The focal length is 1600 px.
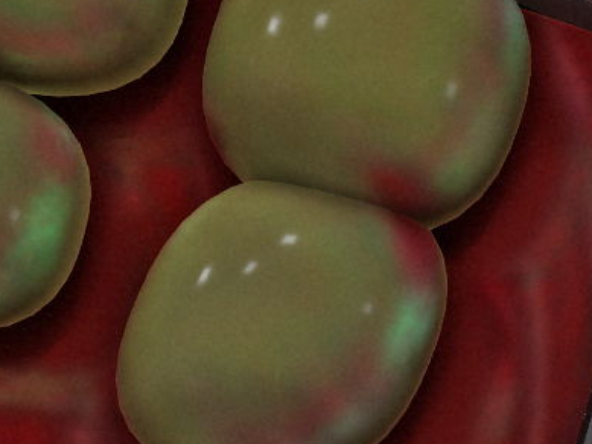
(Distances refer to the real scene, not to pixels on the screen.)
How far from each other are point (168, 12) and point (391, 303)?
5.9cm

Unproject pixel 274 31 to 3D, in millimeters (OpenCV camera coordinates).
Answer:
(-3, -30, 251)

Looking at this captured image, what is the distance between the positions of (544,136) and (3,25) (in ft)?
0.301

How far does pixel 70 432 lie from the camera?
0.265 meters

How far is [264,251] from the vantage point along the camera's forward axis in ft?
0.806

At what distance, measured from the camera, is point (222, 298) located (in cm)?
24.5

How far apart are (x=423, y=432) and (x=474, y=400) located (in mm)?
10

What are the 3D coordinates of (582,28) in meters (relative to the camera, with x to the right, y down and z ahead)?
(0.049, -0.033, 0.274)

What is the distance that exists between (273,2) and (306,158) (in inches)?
1.00

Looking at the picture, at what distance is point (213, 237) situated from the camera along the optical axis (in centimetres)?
24.8

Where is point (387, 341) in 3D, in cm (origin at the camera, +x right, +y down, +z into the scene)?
(1.4, 1.9, 24.8)

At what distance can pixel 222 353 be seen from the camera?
0.244 metres

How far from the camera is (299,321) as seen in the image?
0.802 ft

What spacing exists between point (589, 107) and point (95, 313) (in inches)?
3.55

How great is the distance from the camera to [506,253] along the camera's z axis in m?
0.270

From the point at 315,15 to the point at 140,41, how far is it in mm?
29

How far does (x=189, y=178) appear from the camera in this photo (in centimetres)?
26.9

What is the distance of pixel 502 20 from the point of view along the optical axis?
0.255m
